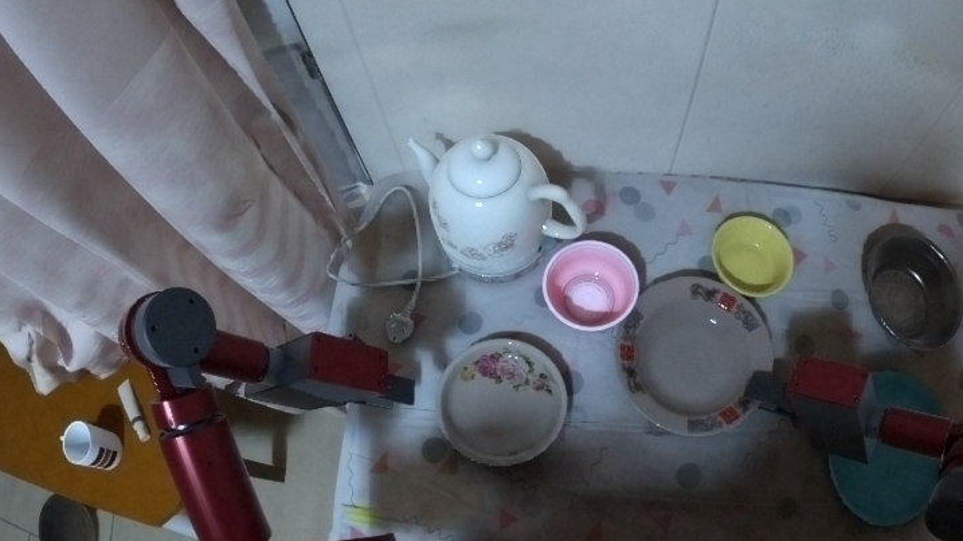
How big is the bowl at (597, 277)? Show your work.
Physical size ≈ 11.8 cm
Edges: (542, 285), (638, 285)
Size in the image = 638 - 542 = 96 px
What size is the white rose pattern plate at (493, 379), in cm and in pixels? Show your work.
Physical size ≈ 15.5 cm
Edges: (435, 402), (566, 402)
Size in the image = 566 - 435 = 131 px
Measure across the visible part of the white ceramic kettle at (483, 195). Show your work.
Physical size ≈ 14.6 cm
Edges: (431, 213), (546, 175)
Size in the image = √((546 - 431)² + (213 - 175)²) = 121 px
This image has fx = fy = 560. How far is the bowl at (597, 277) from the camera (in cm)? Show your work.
Depth = focal length × physical size / size in the image = 560 × 11.8 / 96 = 68.8 cm
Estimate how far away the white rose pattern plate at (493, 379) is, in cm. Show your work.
Depth = focal length × physical size / size in the image = 560 × 15.5 / 131 = 66.3 cm
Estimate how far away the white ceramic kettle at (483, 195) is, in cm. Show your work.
Depth = focal length × physical size / size in the image = 560 × 14.6 / 121 = 67.6 cm
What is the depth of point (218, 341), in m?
0.457
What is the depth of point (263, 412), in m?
1.441
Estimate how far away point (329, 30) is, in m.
0.594
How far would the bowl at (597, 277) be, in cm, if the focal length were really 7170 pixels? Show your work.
Depth = focal length × physical size / size in the image = 7170 × 11.8 / 96 = 881.3 cm
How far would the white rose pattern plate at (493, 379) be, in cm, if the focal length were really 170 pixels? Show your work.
Depth = focal length × physical size / size in the image = 170 × 15.5 / 131 = 20.1 cm
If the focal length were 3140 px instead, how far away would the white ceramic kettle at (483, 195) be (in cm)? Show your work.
Depth = focal length × physical size / size in the image = 3140 × 14.6 / 121 = 378.9 cm
